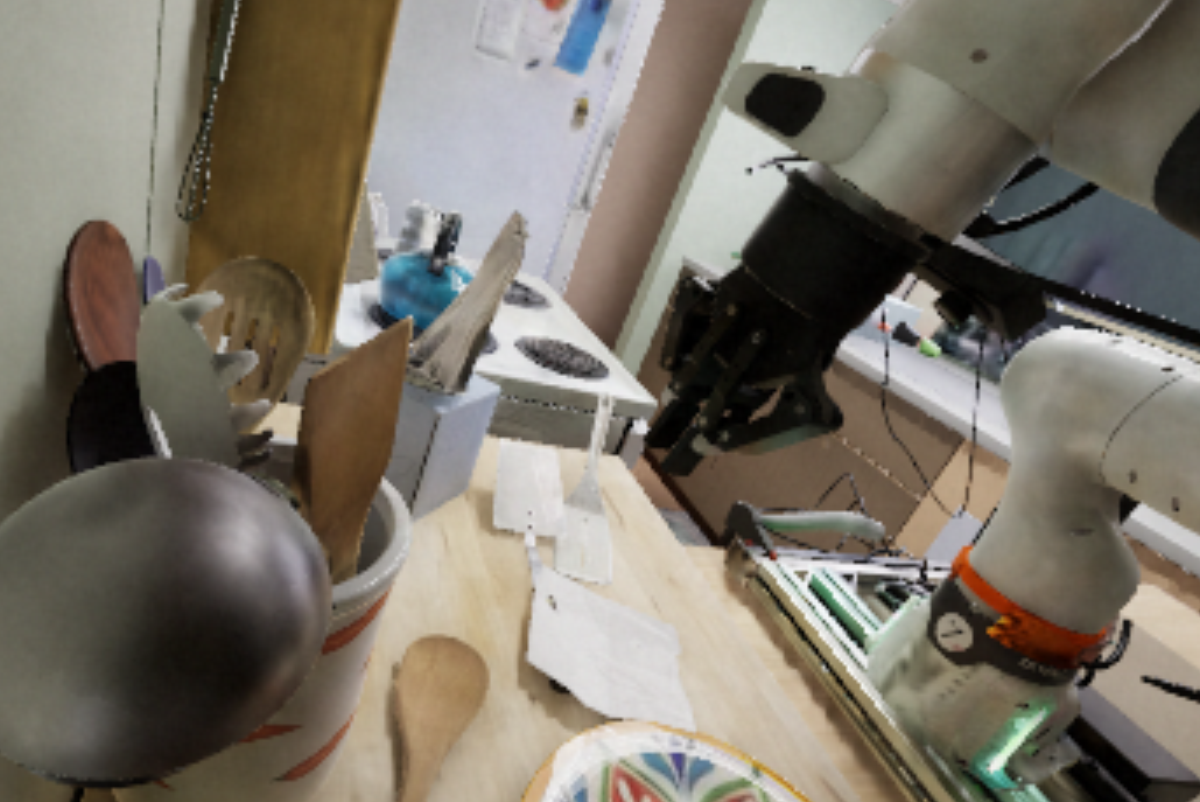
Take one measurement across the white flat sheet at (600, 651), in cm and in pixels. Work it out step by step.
True size ~ 14.3 cm
Endpoints: (532, 619), (685, 692)
Size in the image = sqrt((685 - 532)**2 + (692 - 619)**2) = 170 px
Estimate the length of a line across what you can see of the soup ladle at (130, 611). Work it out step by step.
True size ~ 7.3 cm
Endpoints: (65, 480), (204, 759)
Size in the image = sqrt((204 - 65)**2 + (759 - 480)**2) = 312 px
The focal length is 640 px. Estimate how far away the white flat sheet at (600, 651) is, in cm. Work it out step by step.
Depth = focal length * true size / size in the image = 640 * 14.3 / 170 = 53.8 cm
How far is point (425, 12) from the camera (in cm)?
147.8
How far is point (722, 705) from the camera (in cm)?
54.9
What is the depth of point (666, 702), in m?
0.514
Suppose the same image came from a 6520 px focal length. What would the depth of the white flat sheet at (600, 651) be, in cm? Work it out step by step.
Depth = focal length * true size / size in the image = 6520 * 14.3 / 170 = 548.4 cm
